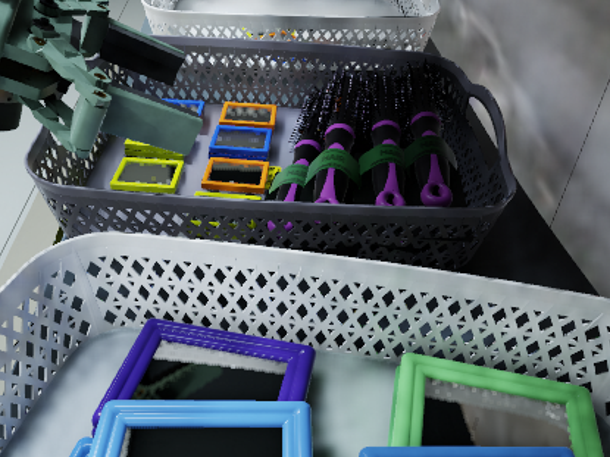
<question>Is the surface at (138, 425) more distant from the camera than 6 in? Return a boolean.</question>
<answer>true</answer>
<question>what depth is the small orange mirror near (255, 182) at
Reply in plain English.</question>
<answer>19 in from the camera.</answer>
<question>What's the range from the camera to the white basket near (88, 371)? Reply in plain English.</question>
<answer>It's 13 in away.</answer>
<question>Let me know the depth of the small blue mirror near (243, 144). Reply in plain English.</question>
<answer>It's roughly 20 in from the lens.</answer>
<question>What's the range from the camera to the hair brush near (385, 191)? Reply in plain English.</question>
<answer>It's roughly 16 in from the lens.</answer>
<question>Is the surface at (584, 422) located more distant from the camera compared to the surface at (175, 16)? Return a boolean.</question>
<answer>false</answer>
